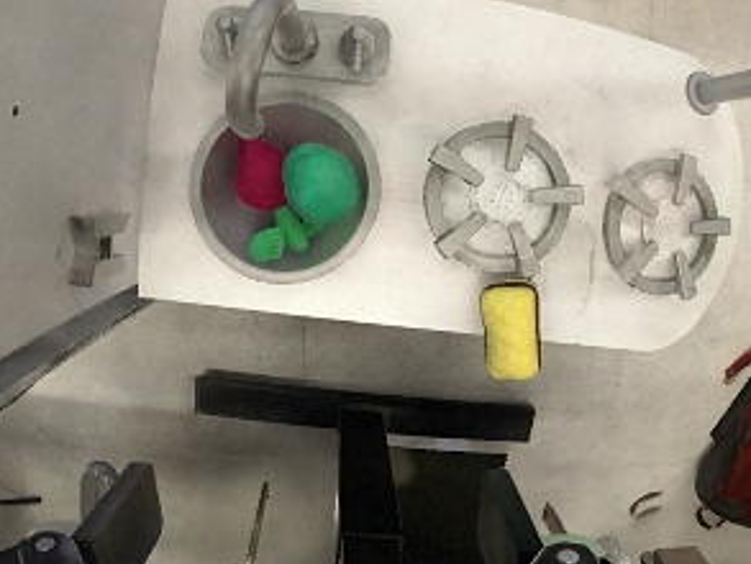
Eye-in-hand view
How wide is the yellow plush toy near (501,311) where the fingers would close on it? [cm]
4.7 centimeters
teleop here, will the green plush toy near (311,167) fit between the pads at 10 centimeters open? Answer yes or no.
yes
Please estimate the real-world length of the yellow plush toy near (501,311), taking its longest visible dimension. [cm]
8.4 centimeters
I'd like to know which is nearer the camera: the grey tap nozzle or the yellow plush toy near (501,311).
the grey tap nozzle
